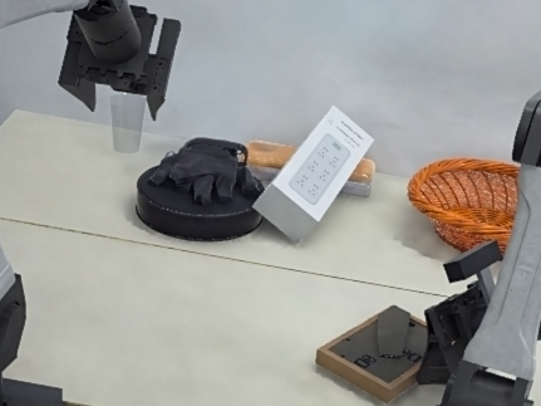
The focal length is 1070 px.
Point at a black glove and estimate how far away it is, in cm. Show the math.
Location: (207, 161)
Endpoints: (156, 170), (249, 170)
Size in pixels = 249 - 156 = 93 px
Physical size ≈ 14.9 cm
Depth = focal length * physical size / size in pixels = 1070 * 14.9 / 93 = 171.4 cm
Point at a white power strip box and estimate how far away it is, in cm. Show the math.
Location: (305, 190)
Endpoints: (291, 155), (338, 192)
Size in pixels = sqrt((338 - 291)^2 + (192 - 155)^2) = 60 px
Physical size ≈ 9.7 cm
Depth = focal length * physical size / size in pixels = 1070 * 9.7 / 60 = 173.0 cm
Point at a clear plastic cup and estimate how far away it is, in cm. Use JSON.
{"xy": [131, 122], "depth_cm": 189.4}
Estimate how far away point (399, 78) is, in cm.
193.5
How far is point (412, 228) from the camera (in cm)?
181.8
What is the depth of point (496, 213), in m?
1.887
